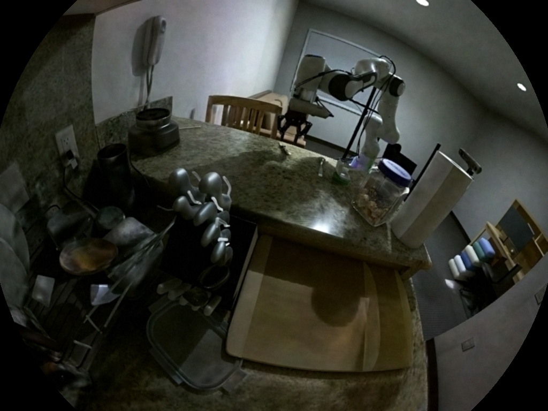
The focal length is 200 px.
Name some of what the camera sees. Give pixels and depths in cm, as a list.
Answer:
- white paper towel roll (411,228): 47.8 cm
- clear jar (376,188): 49.6 cm

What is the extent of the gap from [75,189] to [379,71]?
47.85 inches

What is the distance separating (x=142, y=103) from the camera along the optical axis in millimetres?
611

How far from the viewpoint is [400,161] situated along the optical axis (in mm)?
1481

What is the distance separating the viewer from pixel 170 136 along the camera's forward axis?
0.555 m

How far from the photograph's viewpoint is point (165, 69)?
63.8 centimetres

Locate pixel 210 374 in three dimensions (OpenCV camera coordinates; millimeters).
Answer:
(-118, 315, 257)

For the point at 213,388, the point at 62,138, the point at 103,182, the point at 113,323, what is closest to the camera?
the point at 213,388

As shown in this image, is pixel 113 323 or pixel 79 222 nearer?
pixel 113 323

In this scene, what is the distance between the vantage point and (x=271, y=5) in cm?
129.4

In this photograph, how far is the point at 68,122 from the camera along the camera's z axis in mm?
295

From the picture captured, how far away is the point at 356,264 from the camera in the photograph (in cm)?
53.3

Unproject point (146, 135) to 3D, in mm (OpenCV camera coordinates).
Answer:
(-393, -217, 489)

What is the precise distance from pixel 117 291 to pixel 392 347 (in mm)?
640

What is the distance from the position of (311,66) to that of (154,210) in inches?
26.52

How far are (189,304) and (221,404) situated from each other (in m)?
0.220

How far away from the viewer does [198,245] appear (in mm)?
282

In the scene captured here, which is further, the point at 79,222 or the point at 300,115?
the point at 300,115
